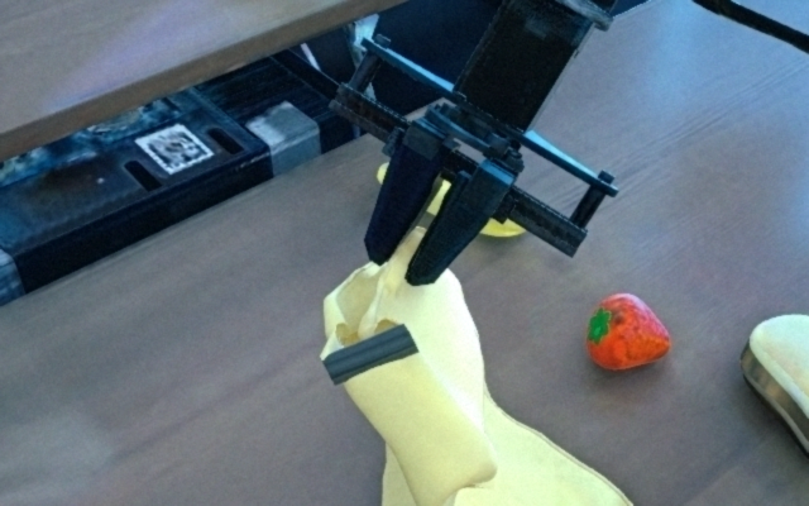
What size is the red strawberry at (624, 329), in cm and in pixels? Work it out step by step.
Real span ≈ 3.9 cm
Edges: (585, 340), (659, 321)
Span in the image = √((659 - 585)² + (340 - 321)²) = 76 px
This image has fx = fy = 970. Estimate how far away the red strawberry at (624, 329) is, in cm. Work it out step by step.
Depth = focal length × real span / span in the image = 970 × 3.9 / 76 = 49.8 cm
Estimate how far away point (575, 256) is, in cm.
57.1
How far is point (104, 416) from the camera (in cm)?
48.7
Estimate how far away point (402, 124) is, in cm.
33.3
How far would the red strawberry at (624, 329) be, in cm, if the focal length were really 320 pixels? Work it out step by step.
Depth = focal length × real span / span in the image = 320 × 3.9 / 76 = 16.4 cm
